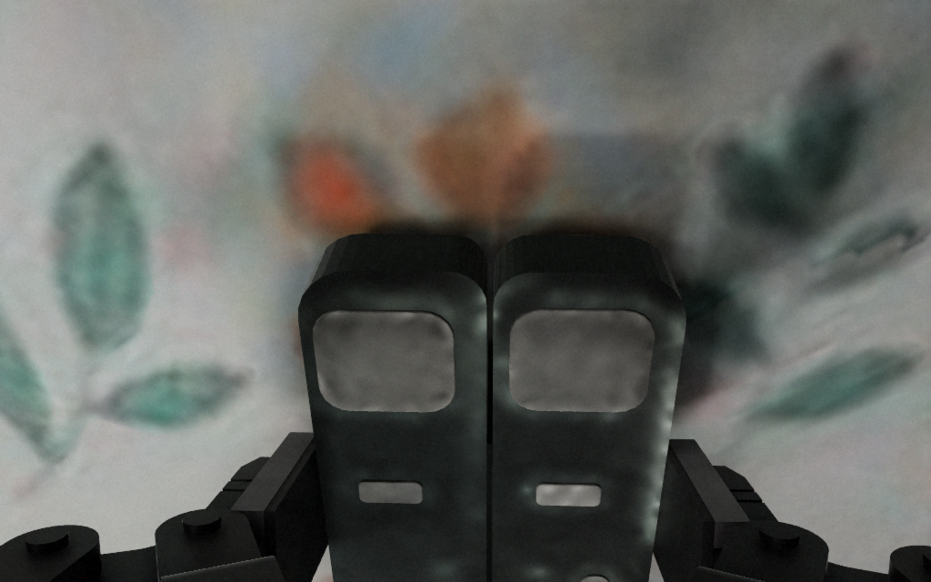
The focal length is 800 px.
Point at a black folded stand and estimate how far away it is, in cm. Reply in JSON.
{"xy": [373, 394], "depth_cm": 13.3}
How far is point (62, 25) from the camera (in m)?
0.127
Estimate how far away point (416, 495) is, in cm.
14.4
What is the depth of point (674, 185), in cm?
13.7
